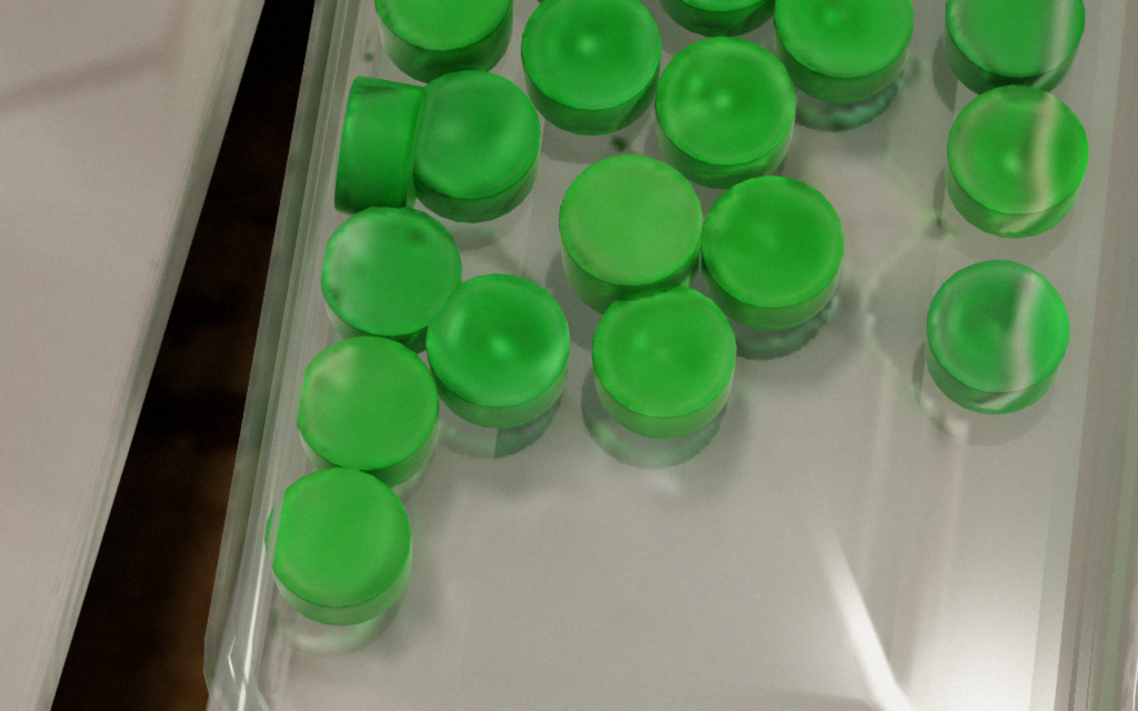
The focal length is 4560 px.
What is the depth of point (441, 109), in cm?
60.9
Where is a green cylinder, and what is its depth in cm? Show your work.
Position in the image: (625, 202)
Edge pixels: (561, 249), (700, 206)
Apparent size = sqrt((700 - 561)^2 + (249 - 206)^2) = 145 px
Physical size ≈ 1.9 cm
Distance = focal length * physical size / apparent size = 4560 * 1.9 / 145 = 59.8 cm
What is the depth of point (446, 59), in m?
0.611
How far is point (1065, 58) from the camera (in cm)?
61.1
